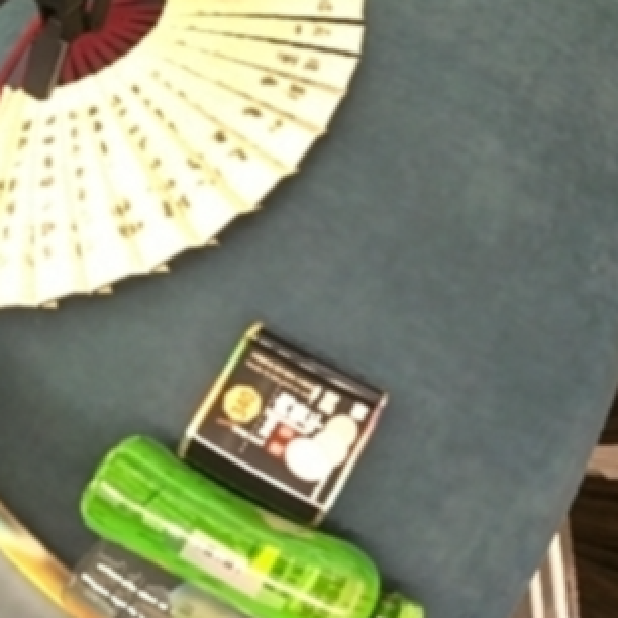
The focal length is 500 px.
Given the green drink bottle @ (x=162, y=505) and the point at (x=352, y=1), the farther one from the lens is the point at (x=352, y=1).
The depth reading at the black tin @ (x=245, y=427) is 274mm.
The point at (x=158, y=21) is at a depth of 387mm.
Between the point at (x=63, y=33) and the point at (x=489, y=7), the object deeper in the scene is the point at (x=489, y=7).
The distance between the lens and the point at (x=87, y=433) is 318mm.
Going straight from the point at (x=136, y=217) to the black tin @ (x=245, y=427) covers 167mm.
